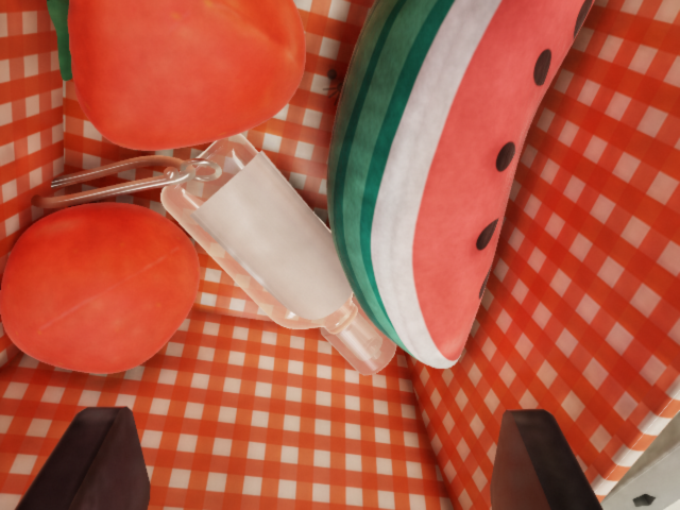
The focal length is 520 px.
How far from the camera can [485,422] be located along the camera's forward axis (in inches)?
6.10

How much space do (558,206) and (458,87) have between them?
47mm

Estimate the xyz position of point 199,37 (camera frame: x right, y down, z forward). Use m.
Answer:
(-0.028, -0.043, 0.103)

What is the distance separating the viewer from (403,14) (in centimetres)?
10.9

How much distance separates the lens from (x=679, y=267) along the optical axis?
0.10m

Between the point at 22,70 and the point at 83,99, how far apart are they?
3.3 cm

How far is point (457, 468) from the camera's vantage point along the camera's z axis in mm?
166

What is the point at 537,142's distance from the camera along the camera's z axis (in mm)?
143

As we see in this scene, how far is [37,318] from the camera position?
0.437 feet

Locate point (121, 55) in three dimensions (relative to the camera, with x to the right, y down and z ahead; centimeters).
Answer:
(-4.3, -4.0, 10.3)

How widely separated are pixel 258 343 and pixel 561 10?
13.9 cm

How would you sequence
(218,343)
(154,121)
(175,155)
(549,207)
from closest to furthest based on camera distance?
(154,121), (549,207), (175,155), (218,343)

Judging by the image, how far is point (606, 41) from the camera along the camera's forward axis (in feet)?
0.40

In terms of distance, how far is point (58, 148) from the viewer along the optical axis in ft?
0.51

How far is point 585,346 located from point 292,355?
102 mm

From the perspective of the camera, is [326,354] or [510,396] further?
[326,354]

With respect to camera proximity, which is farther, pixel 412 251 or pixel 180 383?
pixel 180 383
